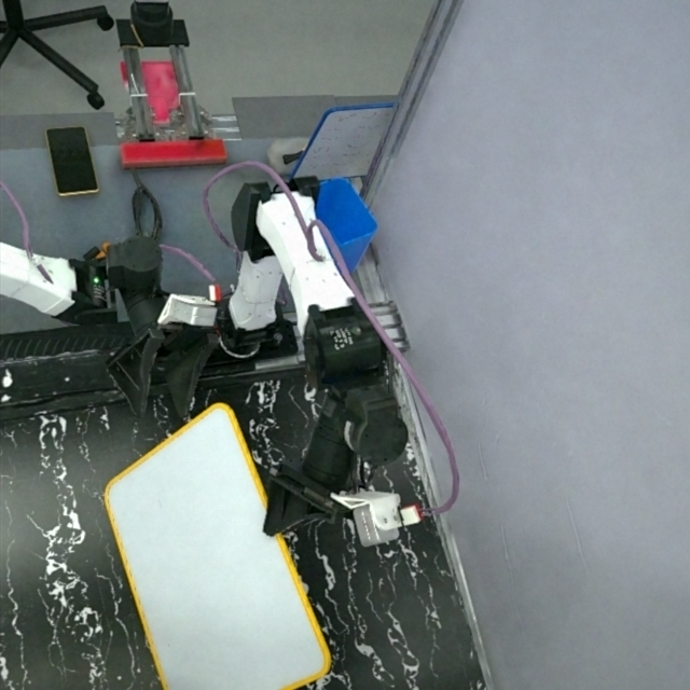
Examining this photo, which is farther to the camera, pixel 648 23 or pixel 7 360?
pixel 7 360

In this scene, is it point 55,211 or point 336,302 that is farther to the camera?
point 55,211

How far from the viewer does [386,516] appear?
767mm

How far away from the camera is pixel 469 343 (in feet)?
3.799

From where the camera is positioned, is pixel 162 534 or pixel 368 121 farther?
pixel 368 121

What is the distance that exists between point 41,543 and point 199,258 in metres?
0.562

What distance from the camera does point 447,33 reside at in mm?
1071

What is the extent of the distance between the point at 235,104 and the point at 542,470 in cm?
100.2

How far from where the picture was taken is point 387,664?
1112 millimetres

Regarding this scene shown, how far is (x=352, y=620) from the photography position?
1.128 m

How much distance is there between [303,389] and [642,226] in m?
0.672

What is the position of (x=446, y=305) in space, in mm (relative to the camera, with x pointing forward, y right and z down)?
(1213, 170, -66)

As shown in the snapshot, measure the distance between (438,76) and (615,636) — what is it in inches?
32.67

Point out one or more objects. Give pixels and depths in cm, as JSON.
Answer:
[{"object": "whiteboard", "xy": [214, 569], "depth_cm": 91.7}, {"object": "red block", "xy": [176, 150], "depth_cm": 141.6}, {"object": "phone", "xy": [67, 165], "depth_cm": 136.0}, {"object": "looped dark cable", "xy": [159, 222], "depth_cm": 133.0}]

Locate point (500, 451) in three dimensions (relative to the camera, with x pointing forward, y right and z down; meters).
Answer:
(1.105, 0.237, 0.162)

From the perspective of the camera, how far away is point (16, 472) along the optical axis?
1.111 meters

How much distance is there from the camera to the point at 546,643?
103.0 cm

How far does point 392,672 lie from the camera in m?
1.109
